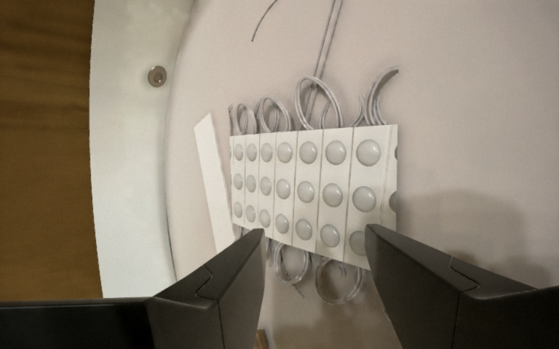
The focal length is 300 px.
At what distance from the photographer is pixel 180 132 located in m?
0.350

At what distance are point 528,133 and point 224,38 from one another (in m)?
0.232

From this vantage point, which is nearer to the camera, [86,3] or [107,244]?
[86,3]

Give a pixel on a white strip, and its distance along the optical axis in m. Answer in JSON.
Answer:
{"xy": [212, 169], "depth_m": 0.291}

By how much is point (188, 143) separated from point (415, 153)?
255 millimetres

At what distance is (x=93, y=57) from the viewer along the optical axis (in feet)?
0.960

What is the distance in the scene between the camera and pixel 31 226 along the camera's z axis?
0.406 metres

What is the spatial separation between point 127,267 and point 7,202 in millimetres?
174

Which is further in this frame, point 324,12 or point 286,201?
point 286,201

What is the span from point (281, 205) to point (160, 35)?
0.759 ft

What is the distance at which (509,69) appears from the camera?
0.113 meters

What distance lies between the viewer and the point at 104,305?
3.5 cm

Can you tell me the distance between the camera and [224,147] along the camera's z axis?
0.276 meters

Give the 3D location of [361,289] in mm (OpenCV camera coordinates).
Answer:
(47, 66, 172)

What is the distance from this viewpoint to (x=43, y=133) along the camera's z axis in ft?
1.154

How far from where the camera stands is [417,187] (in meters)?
0.143

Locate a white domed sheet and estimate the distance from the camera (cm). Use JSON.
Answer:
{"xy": [306, 202], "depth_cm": 18.8}

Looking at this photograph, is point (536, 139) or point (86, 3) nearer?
point (536, 139)

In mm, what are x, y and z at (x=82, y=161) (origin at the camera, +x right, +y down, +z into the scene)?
(-259, -18, 393)
